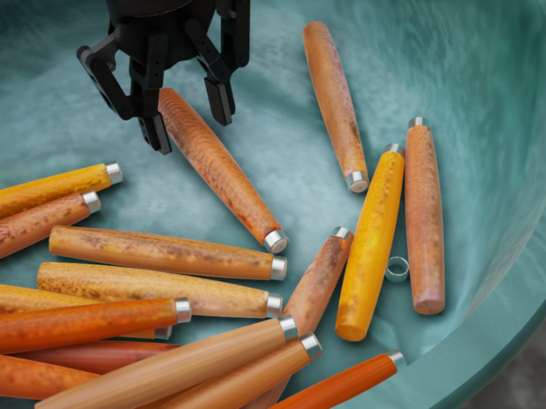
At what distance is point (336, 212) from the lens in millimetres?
832

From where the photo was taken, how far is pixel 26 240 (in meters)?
0.790

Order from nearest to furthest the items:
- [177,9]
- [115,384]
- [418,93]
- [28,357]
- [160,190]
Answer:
1. [115,384]
2. [28,357]
3. [177,9]
4. [160,190]
5. [418,93]

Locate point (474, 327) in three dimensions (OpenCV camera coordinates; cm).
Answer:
(11.0, 6.7, 58.2)

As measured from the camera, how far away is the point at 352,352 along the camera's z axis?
759 millimetres

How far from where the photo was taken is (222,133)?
87.7 centimetres

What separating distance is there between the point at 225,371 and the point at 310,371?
3.15 inches

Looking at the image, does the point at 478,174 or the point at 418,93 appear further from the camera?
the point at 418,93

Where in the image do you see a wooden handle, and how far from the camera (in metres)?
(191, 131), 0.838 metres

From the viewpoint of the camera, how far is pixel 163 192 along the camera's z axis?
837 mm

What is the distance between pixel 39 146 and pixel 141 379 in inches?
10.68

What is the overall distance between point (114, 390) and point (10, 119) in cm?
31.1

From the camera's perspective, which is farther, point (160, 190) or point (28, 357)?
point (160, 190)

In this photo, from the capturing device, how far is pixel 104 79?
768 mm

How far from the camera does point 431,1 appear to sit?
2.806 feet

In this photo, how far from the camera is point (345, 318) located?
745 millimetres

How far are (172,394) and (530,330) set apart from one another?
0.244 meters

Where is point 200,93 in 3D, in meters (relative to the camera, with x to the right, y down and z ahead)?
(-0.061, -0.094, 0.906)

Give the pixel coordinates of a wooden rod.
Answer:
(122,391)
